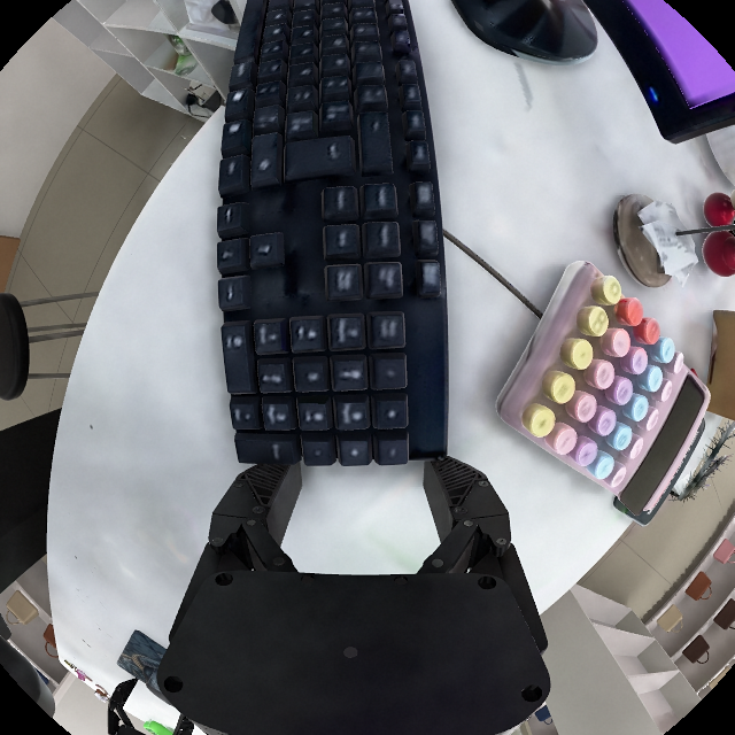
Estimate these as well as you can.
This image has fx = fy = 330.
The range from the camera to the small receipt spike at x=651, y=257 is 159 mm.
The straight-line distance between the small receipt spike at x=651, y=257 and the spot at pixel x=284, y=118 is 258 mm.
The spot at pixel x=366, y=15 is at a depth of 118 mm.
A straight line from the black keyboard at x=372, y=242 to the pink pastel calculator at x=586, y=385 would be 139 mm long.
